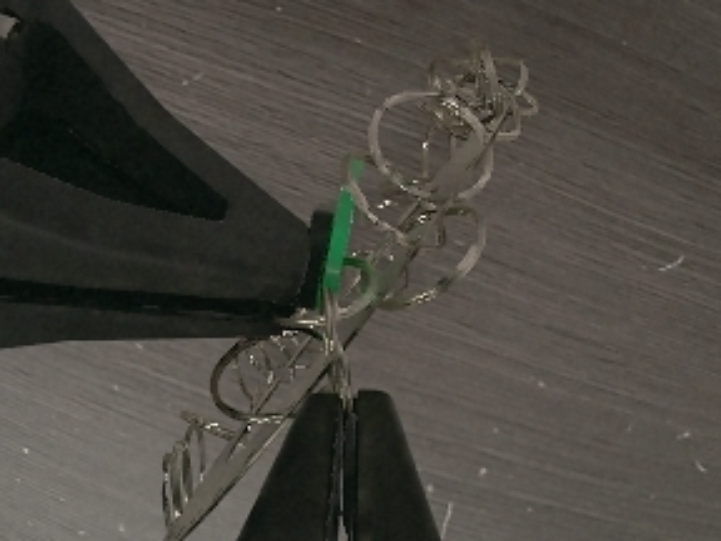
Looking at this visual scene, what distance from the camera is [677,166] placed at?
0.283 m

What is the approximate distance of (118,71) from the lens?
0.125 meters

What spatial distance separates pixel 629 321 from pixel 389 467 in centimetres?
22.6

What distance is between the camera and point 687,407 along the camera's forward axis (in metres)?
0.290

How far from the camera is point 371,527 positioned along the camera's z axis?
0.075 meters

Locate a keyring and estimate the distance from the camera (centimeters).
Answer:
(464, 118), 14.1 centimeters

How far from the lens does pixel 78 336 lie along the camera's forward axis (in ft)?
0.369

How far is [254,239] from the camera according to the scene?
0.383 feet

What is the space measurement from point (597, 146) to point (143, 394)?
20.2cm

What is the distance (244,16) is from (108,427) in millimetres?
169

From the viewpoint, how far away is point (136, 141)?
0.123m

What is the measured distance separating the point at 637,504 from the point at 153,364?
205 millimetres

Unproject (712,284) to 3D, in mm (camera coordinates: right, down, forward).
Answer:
(145, 8, 287)

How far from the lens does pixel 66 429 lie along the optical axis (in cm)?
28.3

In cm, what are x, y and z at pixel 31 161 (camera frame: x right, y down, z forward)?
(-6.5, -2.0, 13.7)
